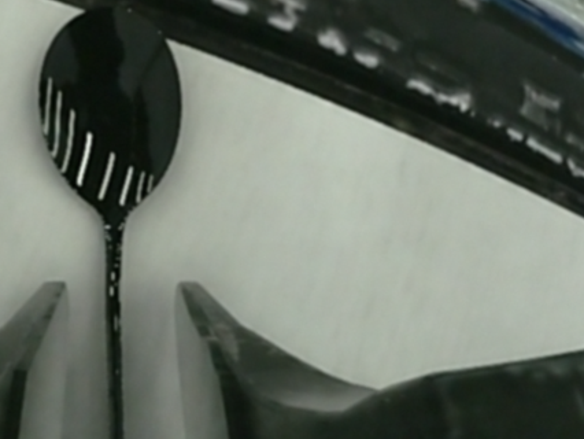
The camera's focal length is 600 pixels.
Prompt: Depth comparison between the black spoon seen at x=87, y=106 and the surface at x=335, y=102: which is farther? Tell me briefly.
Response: The surface at x=335, y=102 is further.

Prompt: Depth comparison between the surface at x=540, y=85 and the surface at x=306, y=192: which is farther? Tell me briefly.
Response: The surface at x=540, y=85 is further.

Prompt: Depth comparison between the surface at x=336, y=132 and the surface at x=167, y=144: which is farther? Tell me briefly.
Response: The surface at x=336, y=132 is further.

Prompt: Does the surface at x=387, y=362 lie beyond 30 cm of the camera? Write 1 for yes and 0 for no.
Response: 0

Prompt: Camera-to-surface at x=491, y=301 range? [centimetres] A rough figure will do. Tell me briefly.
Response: That's 20 cm.

